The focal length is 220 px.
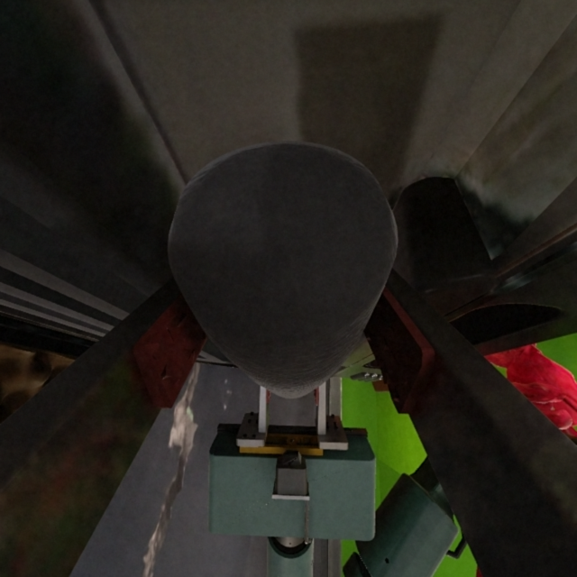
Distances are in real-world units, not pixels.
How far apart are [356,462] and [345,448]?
0.56 inches

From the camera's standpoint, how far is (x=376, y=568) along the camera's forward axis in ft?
0.680

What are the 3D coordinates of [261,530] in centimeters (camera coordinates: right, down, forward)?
(-2.5, 21.7, 19.8)

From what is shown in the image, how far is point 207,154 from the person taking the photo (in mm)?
70

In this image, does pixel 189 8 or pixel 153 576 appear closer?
pixel 189 8

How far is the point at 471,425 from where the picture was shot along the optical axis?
0.028 metres

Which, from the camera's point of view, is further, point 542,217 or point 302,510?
point 302,510

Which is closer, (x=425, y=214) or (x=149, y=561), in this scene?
(x=425, y=214)

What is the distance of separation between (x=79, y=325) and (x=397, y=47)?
0.253 metres

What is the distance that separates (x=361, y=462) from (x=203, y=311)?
229 mm

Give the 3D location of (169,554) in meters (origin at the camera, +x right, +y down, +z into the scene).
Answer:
(-0.169, 0.380, 0.314)

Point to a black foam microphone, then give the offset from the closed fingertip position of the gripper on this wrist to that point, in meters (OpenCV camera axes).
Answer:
(280, 212), offset (-0.001, -0.009, -0.042)

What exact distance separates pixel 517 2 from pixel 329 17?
0.032 metres

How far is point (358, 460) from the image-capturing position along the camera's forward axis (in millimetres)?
193

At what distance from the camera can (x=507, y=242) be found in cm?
4.5

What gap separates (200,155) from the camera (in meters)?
0.071

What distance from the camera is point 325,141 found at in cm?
6.2

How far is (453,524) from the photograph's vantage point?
8.44 inches
